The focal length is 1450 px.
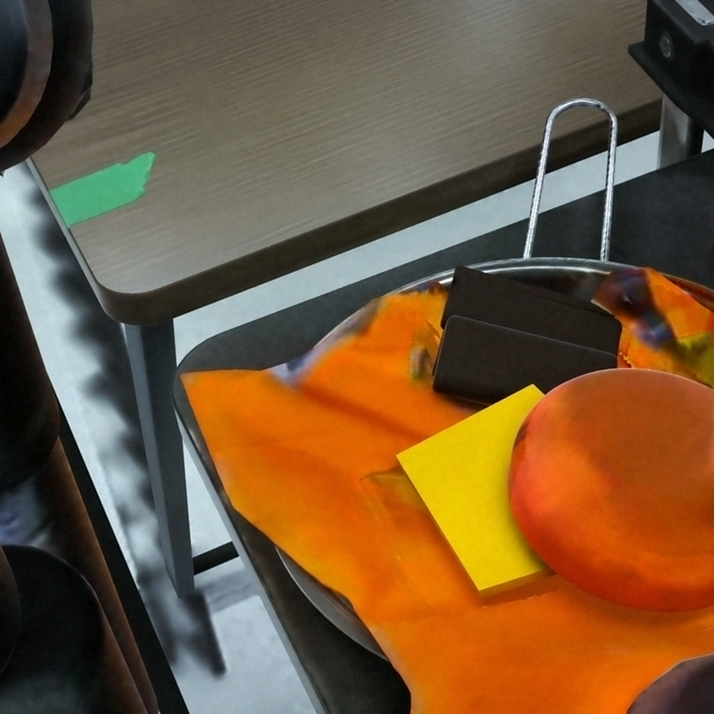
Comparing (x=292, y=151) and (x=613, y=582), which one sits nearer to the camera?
(x=613, y=582)

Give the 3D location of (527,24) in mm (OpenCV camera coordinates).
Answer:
(68, -132, 575)

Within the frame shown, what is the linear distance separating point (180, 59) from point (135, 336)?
0.131 metres

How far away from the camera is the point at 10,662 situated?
0.533 ft

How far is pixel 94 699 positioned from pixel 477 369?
20.1cm

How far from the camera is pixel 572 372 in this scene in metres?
0.359

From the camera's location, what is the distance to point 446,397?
0.360 meters

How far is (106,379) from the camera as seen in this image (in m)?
1.414

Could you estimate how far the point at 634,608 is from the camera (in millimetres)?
294

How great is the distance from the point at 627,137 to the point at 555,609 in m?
0.274

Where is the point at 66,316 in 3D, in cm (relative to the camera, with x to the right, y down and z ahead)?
(-29.7, -4.1, 148.4)

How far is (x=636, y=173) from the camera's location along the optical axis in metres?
1.553

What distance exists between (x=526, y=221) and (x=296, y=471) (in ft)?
0.452

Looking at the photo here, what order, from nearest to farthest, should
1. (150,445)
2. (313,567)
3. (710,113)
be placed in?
(313,567) → (710,113) → (150,445)

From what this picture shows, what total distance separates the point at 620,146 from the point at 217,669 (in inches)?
29.78

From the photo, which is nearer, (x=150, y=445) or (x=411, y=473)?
(x=411, y=473)

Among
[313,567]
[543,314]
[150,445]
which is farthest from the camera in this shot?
[150,445]

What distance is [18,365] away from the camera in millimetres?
162

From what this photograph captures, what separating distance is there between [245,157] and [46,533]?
365 millimetres

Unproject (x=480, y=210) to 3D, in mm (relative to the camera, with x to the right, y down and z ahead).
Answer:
(131, -155, 1536)

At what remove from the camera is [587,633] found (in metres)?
0.300

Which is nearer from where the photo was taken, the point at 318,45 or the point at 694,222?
the point at 694,222

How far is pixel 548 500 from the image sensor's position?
0.295 m
